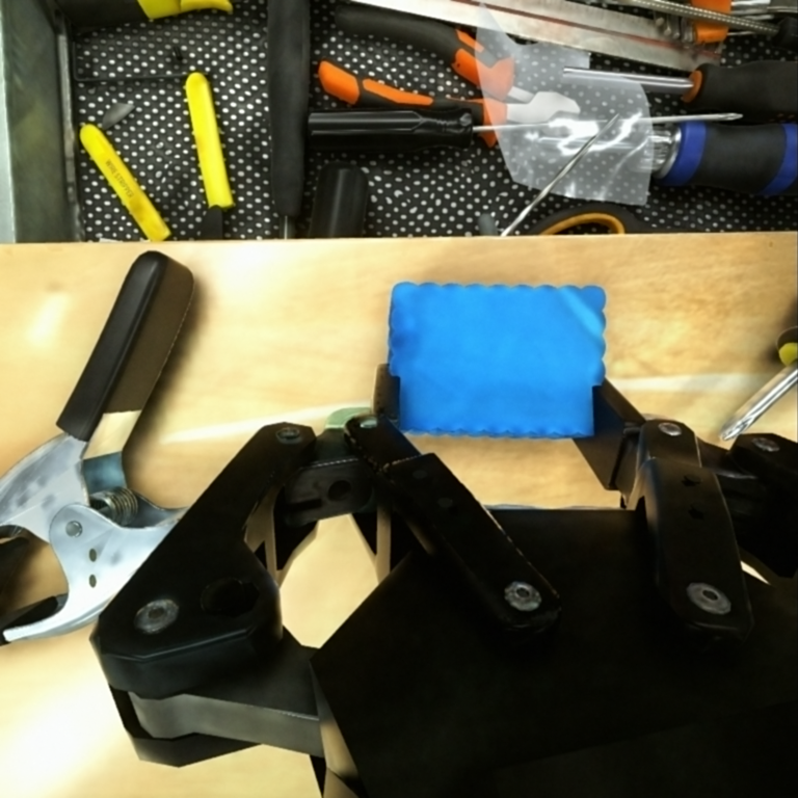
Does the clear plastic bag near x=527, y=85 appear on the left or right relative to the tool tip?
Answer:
right
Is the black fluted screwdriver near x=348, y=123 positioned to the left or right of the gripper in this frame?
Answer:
left
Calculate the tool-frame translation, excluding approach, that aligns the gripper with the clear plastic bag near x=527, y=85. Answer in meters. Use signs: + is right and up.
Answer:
0.046, 0.107
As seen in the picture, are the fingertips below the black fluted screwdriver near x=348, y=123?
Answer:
yes
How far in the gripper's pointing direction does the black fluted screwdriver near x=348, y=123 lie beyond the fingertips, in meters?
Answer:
0.162
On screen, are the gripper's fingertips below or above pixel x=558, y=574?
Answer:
above
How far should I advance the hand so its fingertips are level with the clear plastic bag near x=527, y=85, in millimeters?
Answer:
171
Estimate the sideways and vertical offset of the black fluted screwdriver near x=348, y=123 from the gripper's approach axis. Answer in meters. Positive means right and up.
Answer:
-0.054, 0.088
